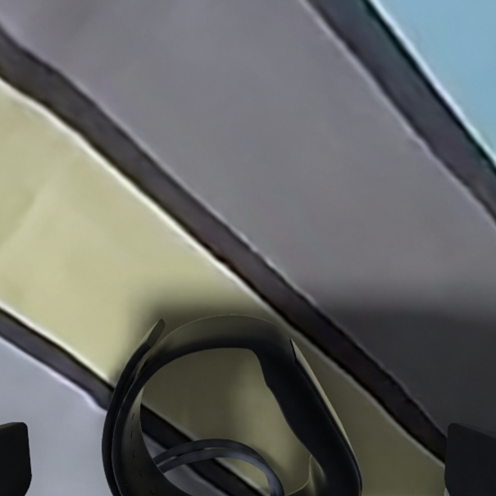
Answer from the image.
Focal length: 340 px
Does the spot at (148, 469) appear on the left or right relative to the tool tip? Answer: left
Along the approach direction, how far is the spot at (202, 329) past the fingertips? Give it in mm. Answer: 7
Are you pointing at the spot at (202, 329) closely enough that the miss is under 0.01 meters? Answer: No.
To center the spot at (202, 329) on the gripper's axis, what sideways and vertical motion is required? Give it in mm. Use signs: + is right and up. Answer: -8, 24
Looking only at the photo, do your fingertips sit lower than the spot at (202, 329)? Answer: Yes.
